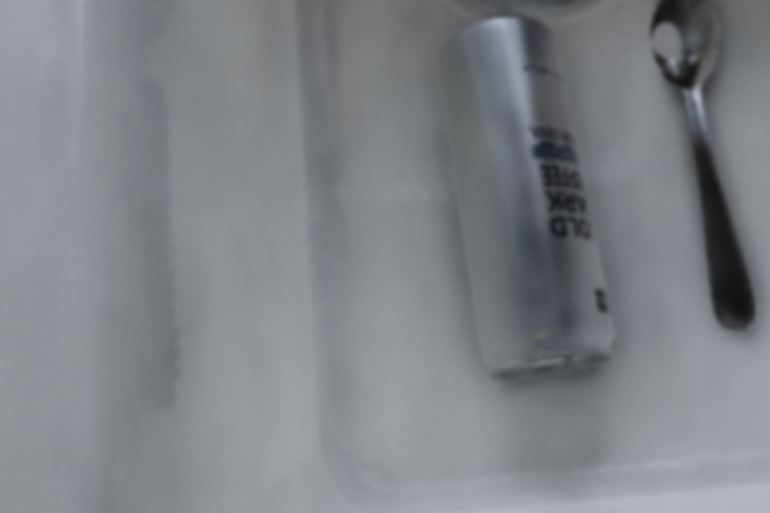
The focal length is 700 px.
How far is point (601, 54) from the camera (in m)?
0.35
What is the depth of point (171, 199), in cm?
18.2
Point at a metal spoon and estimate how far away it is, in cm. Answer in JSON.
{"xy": [720, 234], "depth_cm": 32.5}
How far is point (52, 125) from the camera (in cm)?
15.6
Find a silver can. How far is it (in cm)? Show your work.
Pixel: (501, 214)
Opposite edges: (484, 15), (553, 372)
Size in the image = √((553 - 484)² + (372 - 15)²) = 364 px
Real size ≈ 15.7 cm
Distance from the camera = focal length × real size / size in the image = 700 × 15.7 / 364 = 30.2 cm
